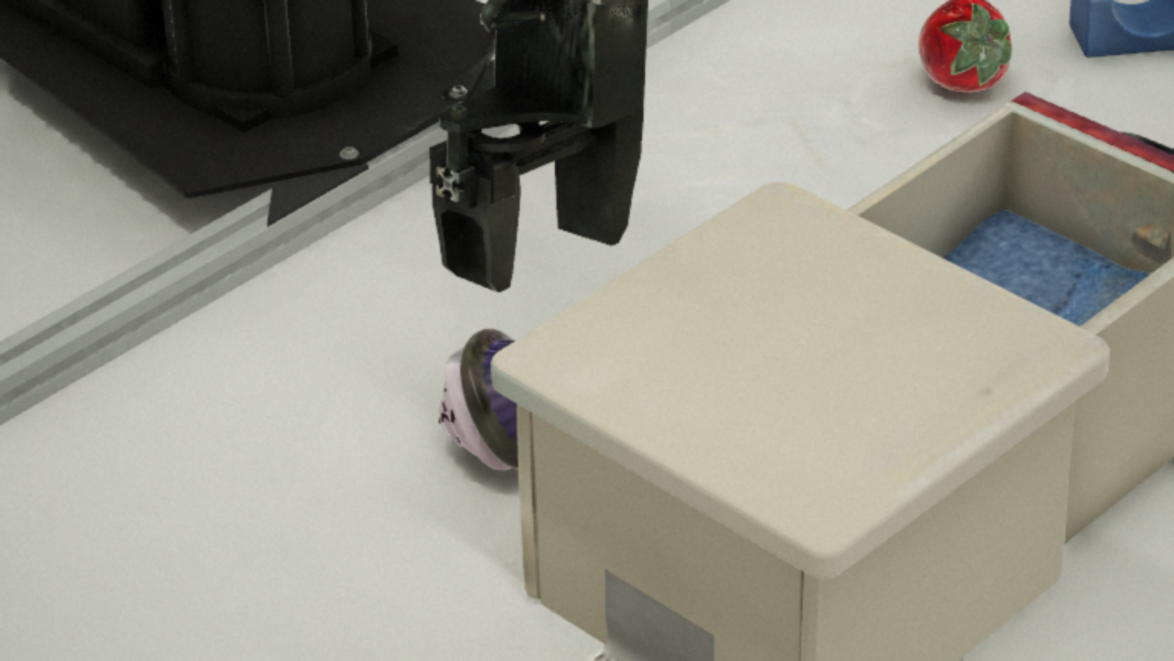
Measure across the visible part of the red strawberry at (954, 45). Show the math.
Real size ≈ 4.0 cm
Edge pixels: (917, 45), (1011, 45)
Size in pixels = 1011 - 917 = 94 px
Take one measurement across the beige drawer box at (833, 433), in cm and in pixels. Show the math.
Real size ≈ 19.7 cm
Edge pixels: (492, 381), (1068, 470)
Size in pixels = sqrt((1068 - 492)^2 + (470 - 381)^2) = 583 px
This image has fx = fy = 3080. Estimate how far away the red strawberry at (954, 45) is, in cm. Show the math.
Depth = focal length * real size / size in pixels = 3080 * 4.0 / 94 = 131.1 cm
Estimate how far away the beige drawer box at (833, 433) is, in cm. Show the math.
Depth = focal length * real size / size in pixels = 3080 * 19.7 / 583 = 104.1 cm
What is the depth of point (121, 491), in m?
1.13
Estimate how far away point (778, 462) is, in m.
0.97
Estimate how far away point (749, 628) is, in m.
0.99
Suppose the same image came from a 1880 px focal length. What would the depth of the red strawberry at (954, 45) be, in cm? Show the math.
Depth = focal length * real size / size in pixels = 1880 * 4.0 / 94 = 80.0 cm
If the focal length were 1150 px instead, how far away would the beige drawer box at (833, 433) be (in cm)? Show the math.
Depth = focal length * real size / size in pixels = 1150 * 19.7 / 583 = 38.9 cm
